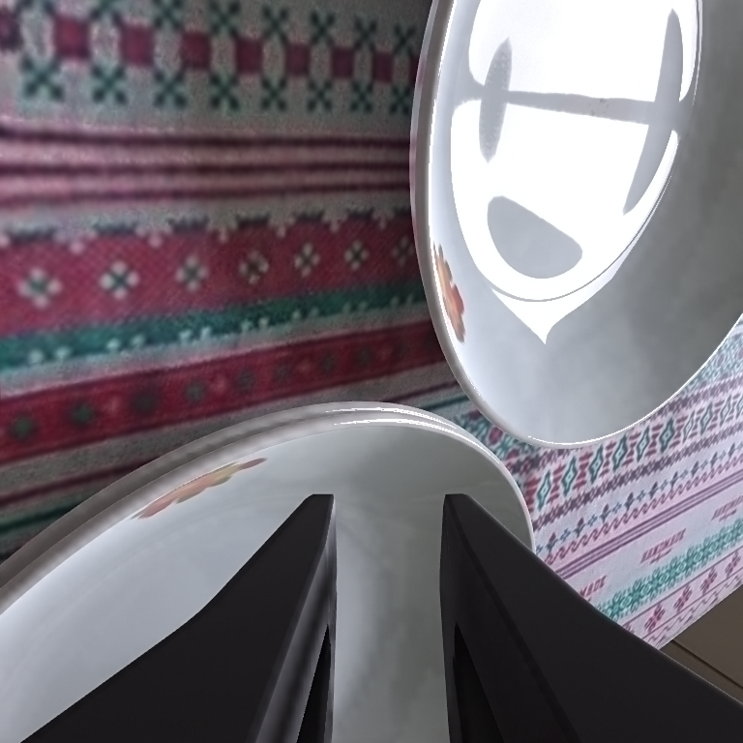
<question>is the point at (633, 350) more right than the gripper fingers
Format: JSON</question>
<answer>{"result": true}</answer>
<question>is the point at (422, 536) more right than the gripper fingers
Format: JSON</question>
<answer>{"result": true}</answer>
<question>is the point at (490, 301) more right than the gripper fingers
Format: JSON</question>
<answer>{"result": true}</answer>
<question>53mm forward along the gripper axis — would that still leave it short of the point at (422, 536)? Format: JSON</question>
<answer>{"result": true}</answer>
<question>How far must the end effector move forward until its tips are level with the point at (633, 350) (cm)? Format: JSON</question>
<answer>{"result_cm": 14}</answer>
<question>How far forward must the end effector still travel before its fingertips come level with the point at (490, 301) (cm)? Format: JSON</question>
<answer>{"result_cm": 12}</answer>
